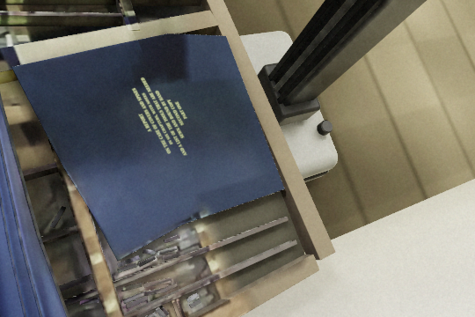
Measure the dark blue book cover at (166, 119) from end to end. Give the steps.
Actual size ≈ 25.0 cm
Edge pixels: (62, 165), (245, 86)
Apparent size = √((245 - 62)² + (165 - 86)²) = 199 px
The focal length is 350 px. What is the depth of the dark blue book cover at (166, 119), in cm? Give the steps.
Distance = focal length × actual size / apparent size = 350 × 25.0 / 199 = 44.0 cm
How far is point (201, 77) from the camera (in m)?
0.465
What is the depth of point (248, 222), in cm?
45.1
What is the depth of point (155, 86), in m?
0.428
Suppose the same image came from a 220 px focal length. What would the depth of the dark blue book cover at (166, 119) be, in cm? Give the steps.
Distance = focal length × actual size / apparent size = 220 × 25.0 / 199 = 27.6 cm
